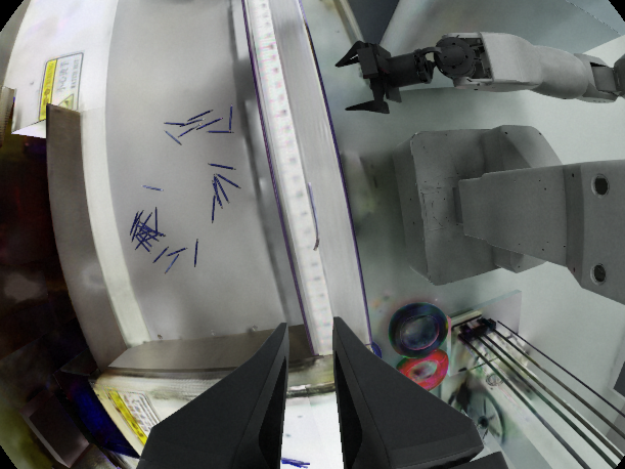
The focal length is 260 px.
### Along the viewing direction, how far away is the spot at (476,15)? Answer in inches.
14.0 inches

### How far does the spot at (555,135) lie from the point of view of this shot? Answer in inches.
36.6 inches

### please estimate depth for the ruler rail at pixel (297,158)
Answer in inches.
5.6 inches

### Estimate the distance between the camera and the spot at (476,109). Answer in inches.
36.6 inches

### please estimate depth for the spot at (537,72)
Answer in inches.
9.9 inches

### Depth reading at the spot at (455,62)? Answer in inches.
11.1 inches

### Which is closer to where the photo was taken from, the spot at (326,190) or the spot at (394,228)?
the spot at (326,190)

